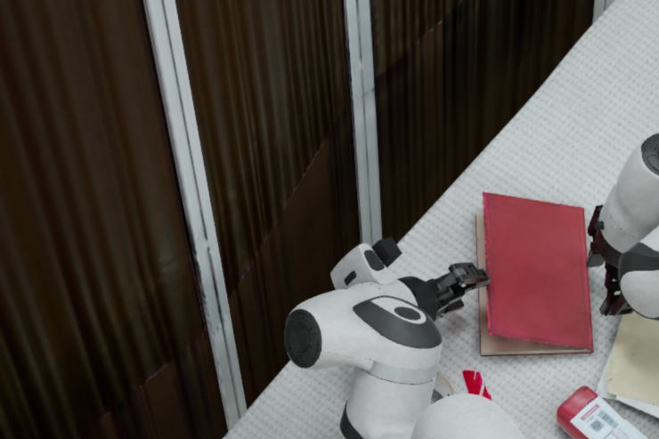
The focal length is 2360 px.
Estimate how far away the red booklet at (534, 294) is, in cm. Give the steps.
True span ≈ 21.2 cm
Opposite edges: (531, 199), (537, 354)
Span in the image = √((537 − 531)² + (354 − 199)²) = 155 px
Distance = focal length × true span / span in the image = 2360 × 21.2 / 155 = 322.8 cm
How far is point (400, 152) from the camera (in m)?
3.593
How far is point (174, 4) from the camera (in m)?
2.509
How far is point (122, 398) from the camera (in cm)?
307.9
